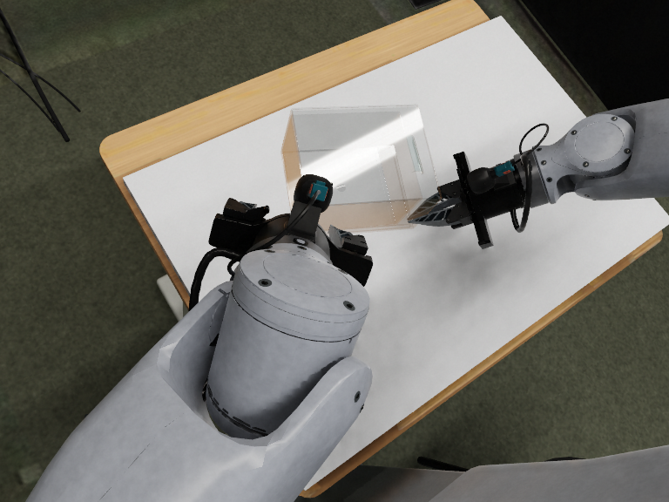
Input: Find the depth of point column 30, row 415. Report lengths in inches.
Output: 47.5 inches from the camera.
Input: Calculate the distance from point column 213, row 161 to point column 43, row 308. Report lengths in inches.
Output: The distance is about 31.4 inches.
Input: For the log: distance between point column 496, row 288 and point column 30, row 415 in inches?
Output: Estimated: 42.9 inches.
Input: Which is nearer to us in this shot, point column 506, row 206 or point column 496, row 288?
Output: Point column 506, row 206 is in front.
